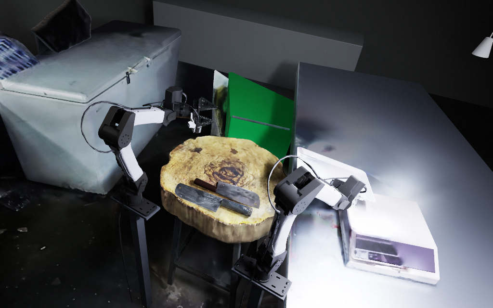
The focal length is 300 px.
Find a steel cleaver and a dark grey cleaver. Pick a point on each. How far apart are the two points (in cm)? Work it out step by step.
Steel cleaver: at (250, 200), depth ≈ 141.2 cm
Dark grey cleaver: at (214, 204), depth ≈ 135.0 cm
Difference across the image ≈ 15.9 cm
Depth difference = 141.2 − 135.0 = 6.2 cm
Total distance = √(difference across the image² + depth difference²) = √(15.9² + 6.2²) = 17.1 cm
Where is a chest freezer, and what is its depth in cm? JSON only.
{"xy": [73, 66], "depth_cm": 212.5}
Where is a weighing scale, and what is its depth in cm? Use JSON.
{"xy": [387, 223], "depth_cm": 127.6}
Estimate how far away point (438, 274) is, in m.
1.157
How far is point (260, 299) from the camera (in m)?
1.161
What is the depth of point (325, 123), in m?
2.145
